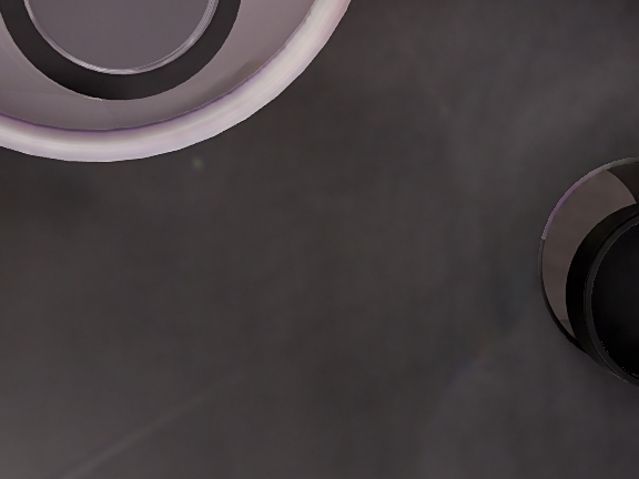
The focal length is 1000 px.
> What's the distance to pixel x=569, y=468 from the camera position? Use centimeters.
roughly 23.9 cm
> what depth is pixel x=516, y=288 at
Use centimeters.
roughly 23.2 cm
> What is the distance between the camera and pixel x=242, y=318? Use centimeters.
roughly 22.3 cm
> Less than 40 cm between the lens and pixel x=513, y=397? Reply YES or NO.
YES
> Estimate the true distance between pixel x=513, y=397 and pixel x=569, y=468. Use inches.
roughly 0.8 in
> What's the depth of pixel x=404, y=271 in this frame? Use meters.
roughly 0.227 m
